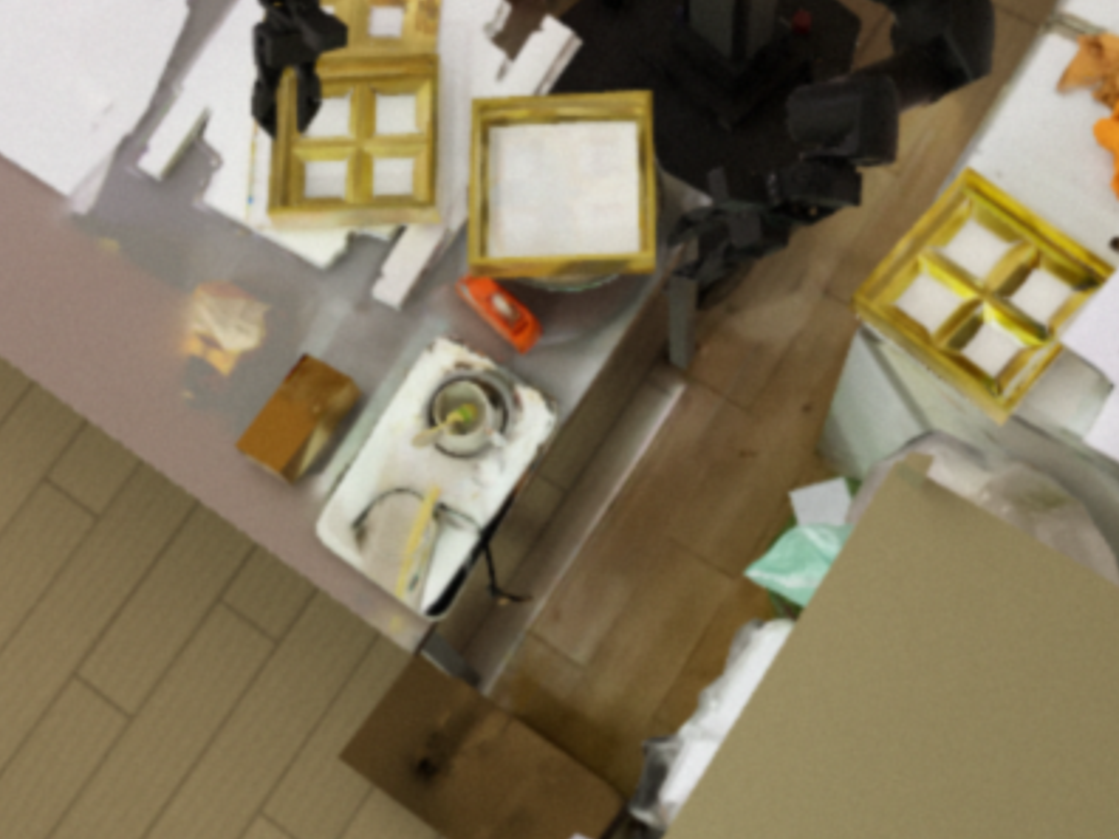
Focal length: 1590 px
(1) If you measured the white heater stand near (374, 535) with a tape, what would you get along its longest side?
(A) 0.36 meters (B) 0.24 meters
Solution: (A)
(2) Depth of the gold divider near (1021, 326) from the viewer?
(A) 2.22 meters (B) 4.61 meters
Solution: (A)
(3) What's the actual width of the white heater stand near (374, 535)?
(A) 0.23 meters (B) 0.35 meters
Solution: (A)
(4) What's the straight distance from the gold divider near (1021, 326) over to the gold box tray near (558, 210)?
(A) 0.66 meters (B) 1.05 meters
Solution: (A)
